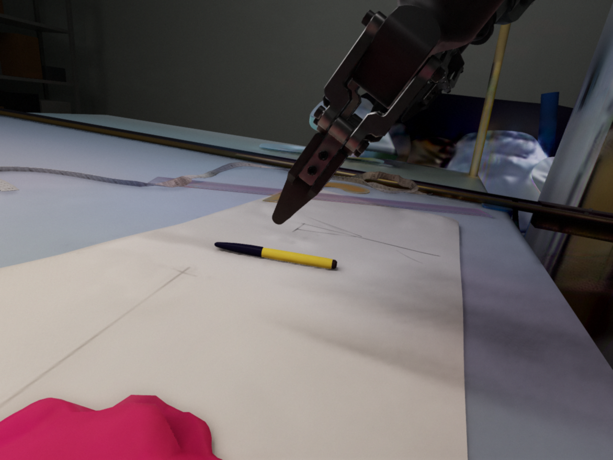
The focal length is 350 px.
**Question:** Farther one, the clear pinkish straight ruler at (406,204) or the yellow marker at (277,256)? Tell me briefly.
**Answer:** The clear pinkish straight ruler.

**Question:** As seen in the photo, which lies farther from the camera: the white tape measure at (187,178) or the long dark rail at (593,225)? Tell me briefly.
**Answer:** My answer is the long dark rail.

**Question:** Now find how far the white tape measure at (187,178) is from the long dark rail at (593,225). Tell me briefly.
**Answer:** Approximately 32.2 in.

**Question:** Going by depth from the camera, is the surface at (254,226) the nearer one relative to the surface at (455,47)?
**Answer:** No.

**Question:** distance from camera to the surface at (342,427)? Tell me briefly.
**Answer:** The camera is 7.1 in from the surface at (342,427).

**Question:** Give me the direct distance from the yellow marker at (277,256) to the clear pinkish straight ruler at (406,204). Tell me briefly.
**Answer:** approx 15.1 in

